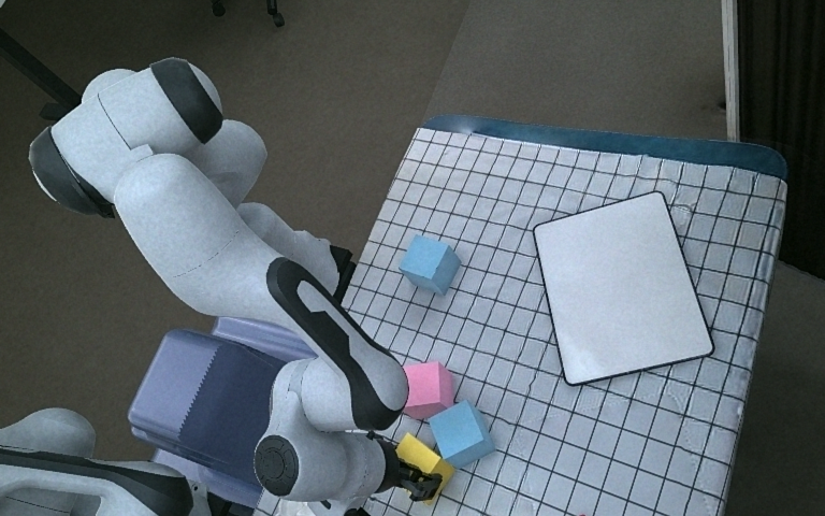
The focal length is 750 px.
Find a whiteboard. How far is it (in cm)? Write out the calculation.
Location: (605, 255)
Endpoints: (547, 307), (689, 271)
Span in pixels = √((689 − 547)² + (307 − 271)²) = 146 px
True span ≈ 22.8 cm
Depth = focal length × true span ÷ span in pixels = 750 × 22.8 ÷ 146 = 117.1 cm
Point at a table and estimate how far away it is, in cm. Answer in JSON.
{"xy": [763, 162], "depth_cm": 122.1}
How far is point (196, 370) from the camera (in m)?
1.428
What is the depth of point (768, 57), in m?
1.105
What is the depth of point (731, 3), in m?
1.056
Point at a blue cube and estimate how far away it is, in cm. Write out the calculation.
Location: (450, 427)
Endpoints: (448, 408), (474, 461)
Span in pixels = √((474 − 448)² + (461 − 408)²) = 59 px
True span ≈ 9.4 cm
Depth = focal length × true span ÷ span in pixels = 750 × 9.4 ÷ 59 = 119.5 cm
